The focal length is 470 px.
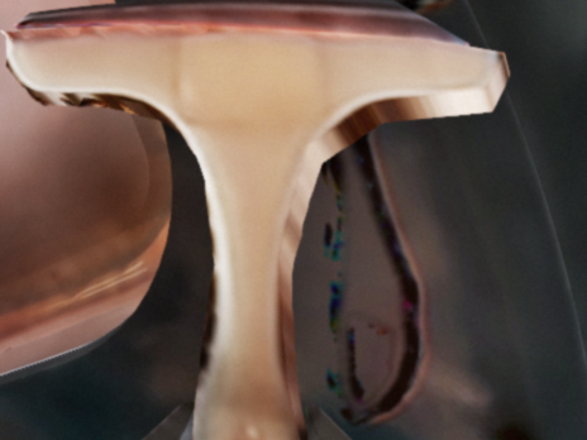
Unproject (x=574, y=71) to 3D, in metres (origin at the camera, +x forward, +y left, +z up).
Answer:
(0.115, -0.082, 0.041)

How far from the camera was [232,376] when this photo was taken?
94 mm

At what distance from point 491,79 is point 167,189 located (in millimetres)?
212

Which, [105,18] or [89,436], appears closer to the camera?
[105,18]

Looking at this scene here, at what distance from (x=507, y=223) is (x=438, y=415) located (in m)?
0.077

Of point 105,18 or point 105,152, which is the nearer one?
point 105,18

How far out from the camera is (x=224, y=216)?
0.093 meters

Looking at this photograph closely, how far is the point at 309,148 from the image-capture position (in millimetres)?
95

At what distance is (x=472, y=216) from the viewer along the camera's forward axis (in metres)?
0.159

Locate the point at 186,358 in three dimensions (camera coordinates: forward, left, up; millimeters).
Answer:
(155, 36, -48)

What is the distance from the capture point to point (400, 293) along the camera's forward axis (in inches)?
6.27

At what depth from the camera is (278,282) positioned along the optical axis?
0.093 meters

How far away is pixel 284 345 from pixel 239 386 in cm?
1.3

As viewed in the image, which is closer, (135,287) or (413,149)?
(413,149)

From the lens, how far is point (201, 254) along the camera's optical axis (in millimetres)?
152

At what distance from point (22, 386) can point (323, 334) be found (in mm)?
115

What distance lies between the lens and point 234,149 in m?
0.094
